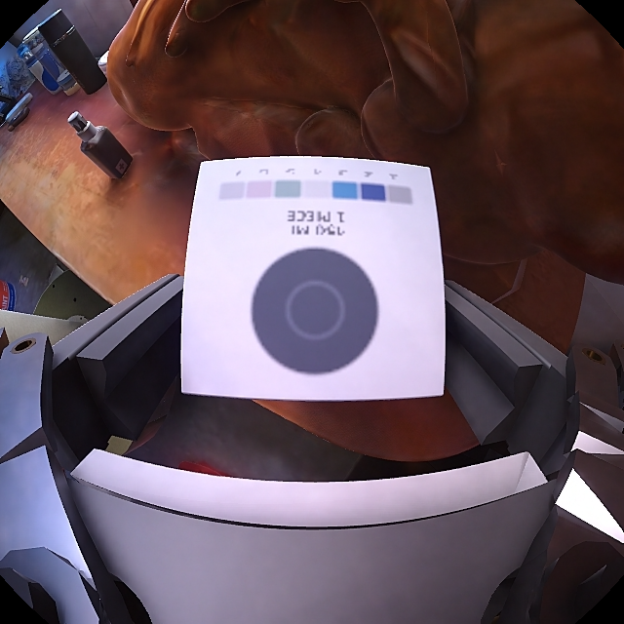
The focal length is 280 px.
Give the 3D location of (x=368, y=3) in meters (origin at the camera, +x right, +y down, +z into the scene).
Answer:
(0.026, -0.144, 0.072)

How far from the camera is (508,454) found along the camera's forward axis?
612mm

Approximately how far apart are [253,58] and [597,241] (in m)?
0.259

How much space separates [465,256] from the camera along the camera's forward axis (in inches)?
7.62

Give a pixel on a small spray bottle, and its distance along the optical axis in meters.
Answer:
(99, 147), 0.254 meters

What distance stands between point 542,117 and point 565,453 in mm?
128

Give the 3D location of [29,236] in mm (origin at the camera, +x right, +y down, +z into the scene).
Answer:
(-1645, -440, 1001)

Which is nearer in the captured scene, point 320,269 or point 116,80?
point 320,269

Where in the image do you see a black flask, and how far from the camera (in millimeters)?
[89,85], 330 millimeters

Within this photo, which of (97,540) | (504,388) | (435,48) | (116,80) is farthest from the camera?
(116,80)

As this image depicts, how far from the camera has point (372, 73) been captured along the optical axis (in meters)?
0.134

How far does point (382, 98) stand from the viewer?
4.65 inches

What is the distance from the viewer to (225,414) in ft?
3.051

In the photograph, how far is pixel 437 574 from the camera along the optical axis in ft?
0.044

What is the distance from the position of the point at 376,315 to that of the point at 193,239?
5.1cm

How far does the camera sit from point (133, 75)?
0.173 meters

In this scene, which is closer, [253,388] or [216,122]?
[253,388]

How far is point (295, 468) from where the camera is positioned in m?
0.911

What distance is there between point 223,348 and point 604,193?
0.151 meters
